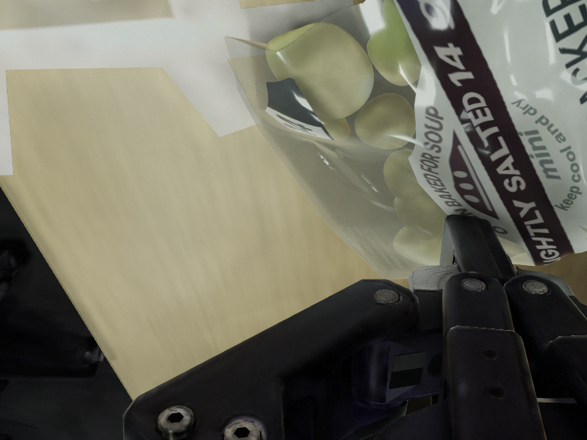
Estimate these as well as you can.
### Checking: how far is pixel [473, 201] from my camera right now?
around 15.5 centimeters

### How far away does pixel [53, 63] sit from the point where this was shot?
around 16.0 centimeters

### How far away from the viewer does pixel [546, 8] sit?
around 12.7 centimeters

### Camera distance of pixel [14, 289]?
around 162.9 centimeters

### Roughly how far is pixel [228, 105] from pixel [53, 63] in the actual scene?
around 4.3 centimeters

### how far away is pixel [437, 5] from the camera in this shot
around 12.5 centimeters

